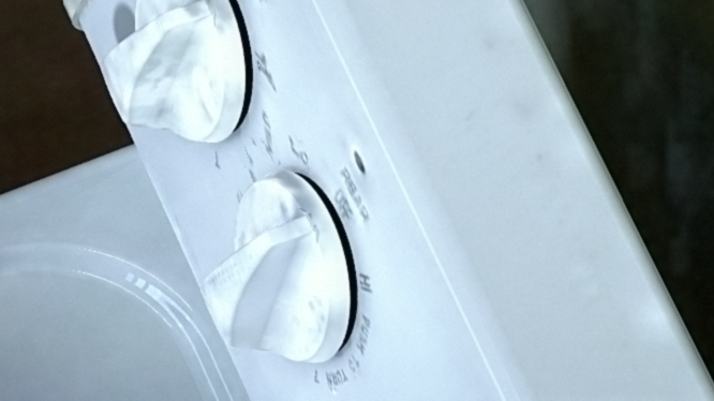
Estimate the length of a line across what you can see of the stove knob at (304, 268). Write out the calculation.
True size ≈ 3.4 cm
Endpoints: (232, 253), (356, 279)
Size in the image = sqrt((356 - 232)^2 + (279 - 253)^2) = 127 px
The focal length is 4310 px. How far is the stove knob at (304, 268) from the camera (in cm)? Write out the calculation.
Distance from the camera = focal length * true size / size in the image = 4310 * 3.4 / 127 = 115.4 cm
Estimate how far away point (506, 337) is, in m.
1.115
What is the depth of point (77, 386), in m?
1.358
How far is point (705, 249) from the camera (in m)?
1.391
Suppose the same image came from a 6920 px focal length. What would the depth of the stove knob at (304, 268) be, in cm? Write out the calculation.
Distance from the camera = focal length * true size / size in the image = 6920 * 3.4 / 127 = 185.3 cm
